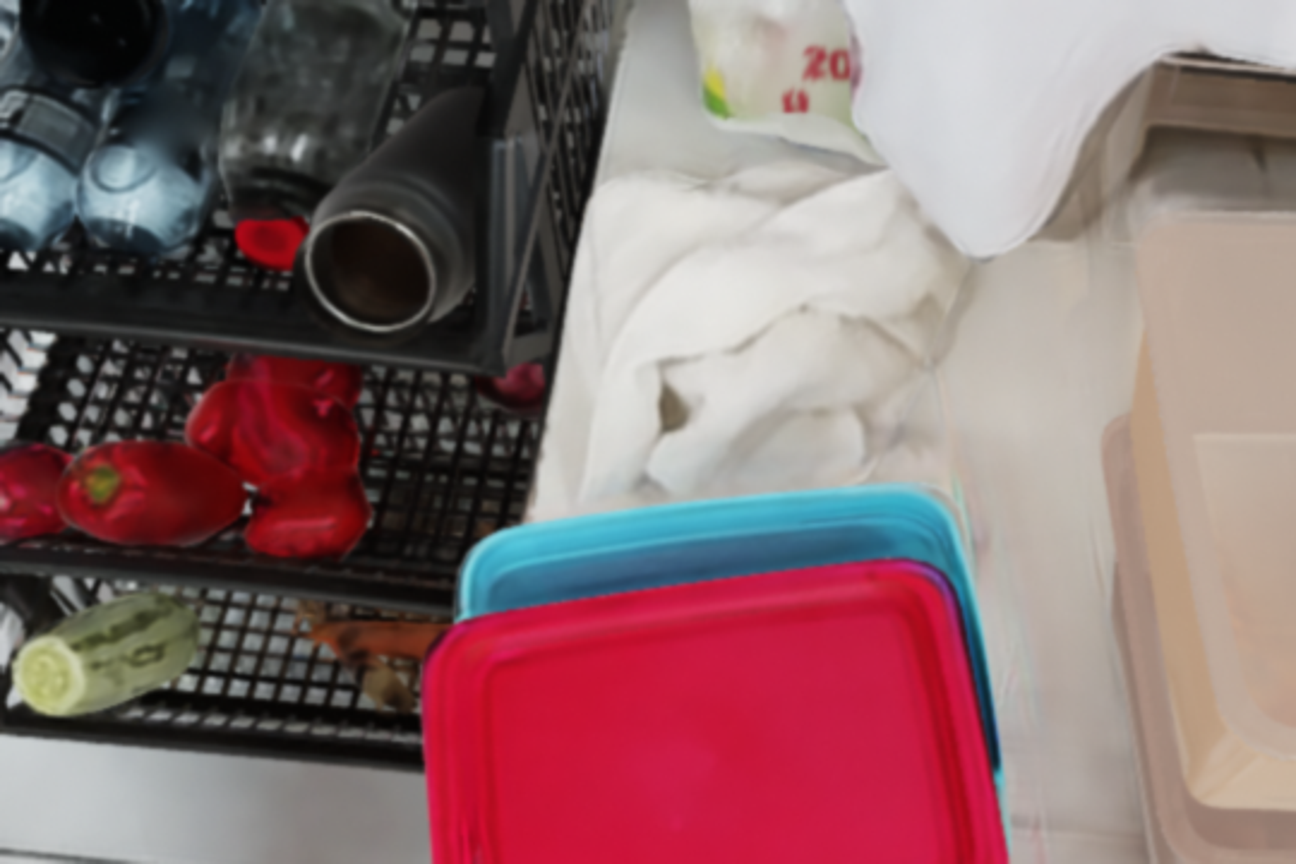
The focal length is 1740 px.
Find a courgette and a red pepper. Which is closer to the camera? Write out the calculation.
Courgette: at (164, 634), depth ≈ 119.9 cm
Red pepper: at (147, 486), depth ≈ 100.2 cm
Depths: 100.2 < 119.9
Closer to the camera: red pepper
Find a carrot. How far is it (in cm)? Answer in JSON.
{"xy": [394, 632], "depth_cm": 127.2}
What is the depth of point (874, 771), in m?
0.48
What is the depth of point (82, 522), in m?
1.01
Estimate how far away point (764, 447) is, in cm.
62.4
